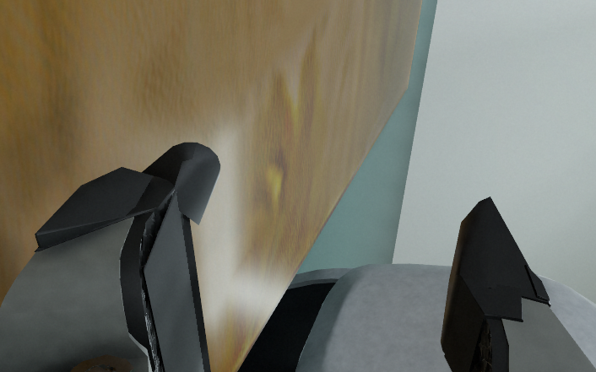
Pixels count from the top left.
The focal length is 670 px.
**Question:** is pixel (196, 351) further away than 20 centimetres from cam
(Y/N)
**Answer:** N

**Question:** Please verify whether the lens is less than 21 centimetres from pixel (393, 355). (Y/N)
**Answer:** N

**Question:** Find the real distance, not the image one, between pixel (196, 351) and pixel (89, 299).
**Answer:** Roughly 3.9 centimetres in a straight line.

**Question:** Camera-to-pixel (349, 300) range?
**Answer:** 47.2 centimetres or so.

**Question:** Given pixel (76, 361) and pixel (421, 344), return the one farther from the camera.
**Answer:** Pixel (421, 344) is the more distant one.

**Question:** Tell me the distance from the viewpoint to pixel (381, 274).
**Answer:** Its depth is about 48.9 centimetres.

**Question:** Report the depth value at pixel (89, 299).
**Answer:** 8.7 centimetres, roughly.

